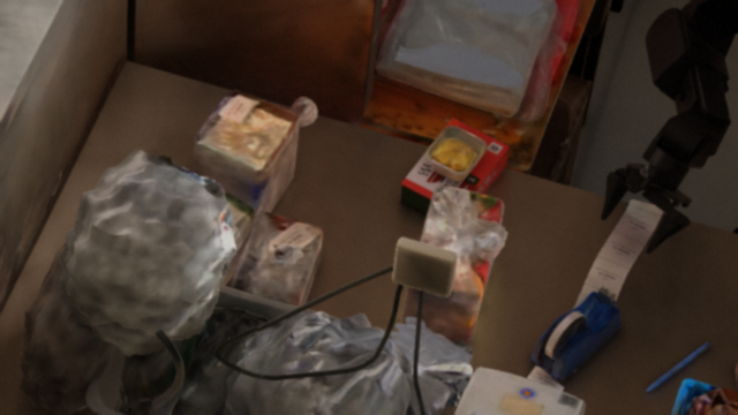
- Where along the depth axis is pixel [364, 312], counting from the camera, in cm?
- 444 cm
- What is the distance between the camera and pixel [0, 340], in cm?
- 436 cm
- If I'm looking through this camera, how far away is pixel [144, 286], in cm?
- 405 cm
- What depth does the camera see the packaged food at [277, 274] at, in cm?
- 437 cm
